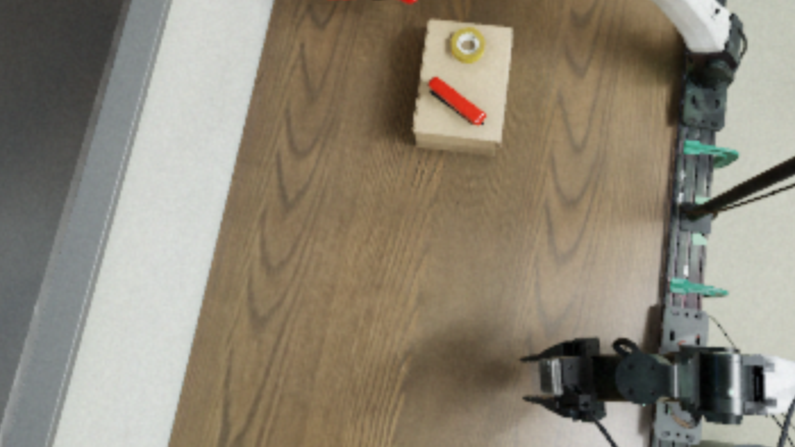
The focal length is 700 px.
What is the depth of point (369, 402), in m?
1.117
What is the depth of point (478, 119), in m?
1.086
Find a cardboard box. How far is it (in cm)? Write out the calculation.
Pixel: (469, 80)
Opposite edges: (420, 82), (506, 92)
Size in pixels = √((506 - 420)² + (92 - 82)²) = 87 px
True size ≈ 13.9 cm
Distance from the camera = focal length × true size / size in pixels = 700 × 13.9 / 87 = 111.8 cm
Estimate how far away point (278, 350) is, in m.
1.138
